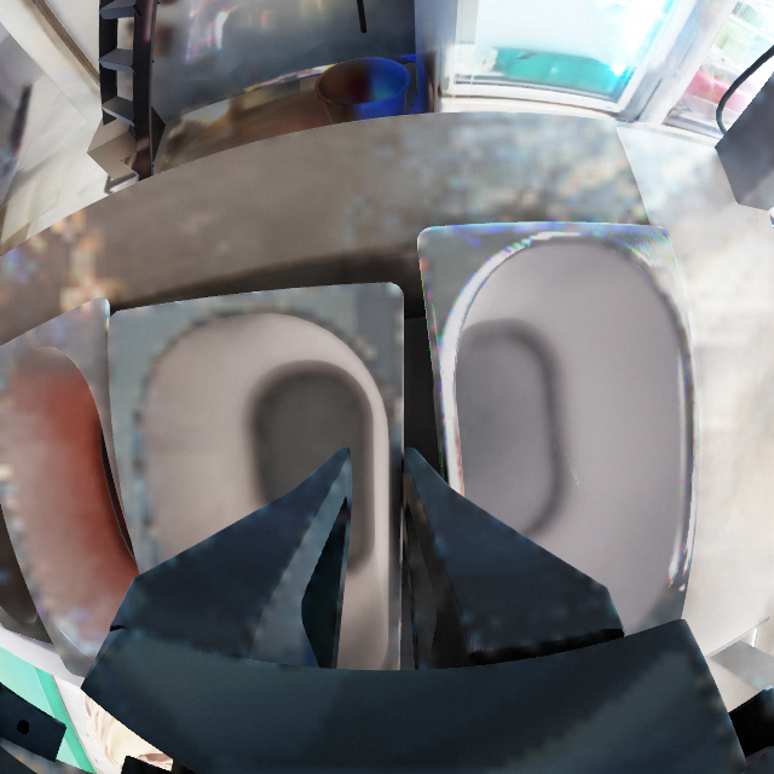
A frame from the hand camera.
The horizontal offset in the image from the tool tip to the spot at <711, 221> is 14 cm right.
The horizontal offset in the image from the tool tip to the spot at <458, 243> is 2 cm right.
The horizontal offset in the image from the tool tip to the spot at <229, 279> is 5 cm left.
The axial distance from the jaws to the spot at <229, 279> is 3 cm.
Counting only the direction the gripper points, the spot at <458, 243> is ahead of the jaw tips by 2 cm.
